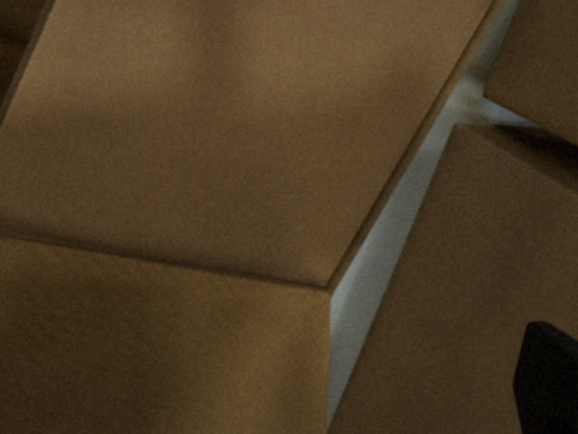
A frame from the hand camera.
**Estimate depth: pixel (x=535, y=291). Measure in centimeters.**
46.4 cm

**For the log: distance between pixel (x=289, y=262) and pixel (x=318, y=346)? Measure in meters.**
0.036 m

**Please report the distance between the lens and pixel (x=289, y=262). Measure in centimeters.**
27.2 cm

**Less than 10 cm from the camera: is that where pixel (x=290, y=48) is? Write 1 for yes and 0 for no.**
0

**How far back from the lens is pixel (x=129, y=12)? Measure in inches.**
7.3 in

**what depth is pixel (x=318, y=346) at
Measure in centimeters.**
28.2 cm

